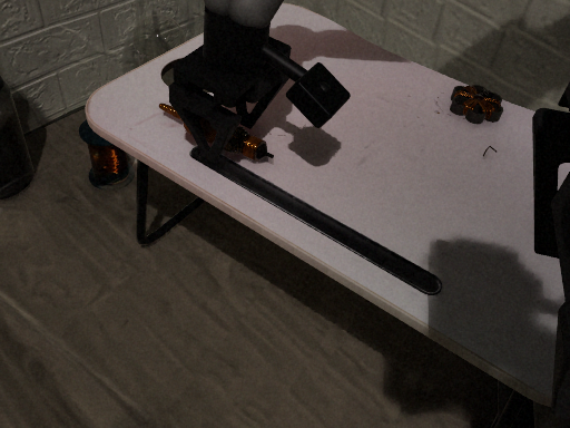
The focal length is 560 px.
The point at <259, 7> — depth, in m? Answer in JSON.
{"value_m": 0.447}
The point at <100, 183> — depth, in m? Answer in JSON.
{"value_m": 0.910}
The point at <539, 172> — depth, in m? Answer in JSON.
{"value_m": 0.265}
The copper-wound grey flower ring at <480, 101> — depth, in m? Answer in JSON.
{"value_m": 0.661}
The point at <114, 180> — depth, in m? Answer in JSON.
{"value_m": 0.904}
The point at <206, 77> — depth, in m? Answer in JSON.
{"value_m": 0.479}
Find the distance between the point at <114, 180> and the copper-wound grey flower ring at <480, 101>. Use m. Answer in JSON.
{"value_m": 0.566}
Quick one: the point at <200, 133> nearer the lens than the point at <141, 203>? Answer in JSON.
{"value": true}
